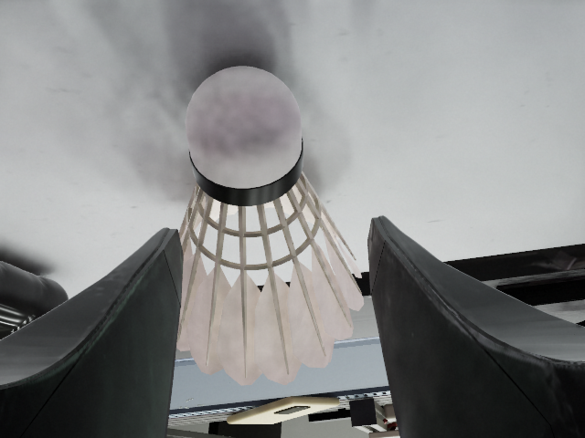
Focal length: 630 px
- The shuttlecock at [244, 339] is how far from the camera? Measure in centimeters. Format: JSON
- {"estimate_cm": 17.1}
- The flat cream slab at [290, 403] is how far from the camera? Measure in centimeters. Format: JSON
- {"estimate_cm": 71.0}
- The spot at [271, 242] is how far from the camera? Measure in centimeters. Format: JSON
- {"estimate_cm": 24.8}
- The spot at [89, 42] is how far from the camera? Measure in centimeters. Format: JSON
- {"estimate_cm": 13.0}
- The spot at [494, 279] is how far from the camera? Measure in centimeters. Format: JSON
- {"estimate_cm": 32.0}
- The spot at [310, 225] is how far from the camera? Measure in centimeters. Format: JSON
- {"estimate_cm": 23.5}
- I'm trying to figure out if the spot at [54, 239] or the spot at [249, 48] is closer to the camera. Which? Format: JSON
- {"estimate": "spot at [249, 48]"}
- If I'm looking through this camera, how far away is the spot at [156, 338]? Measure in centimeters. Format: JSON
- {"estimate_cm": 12.0}
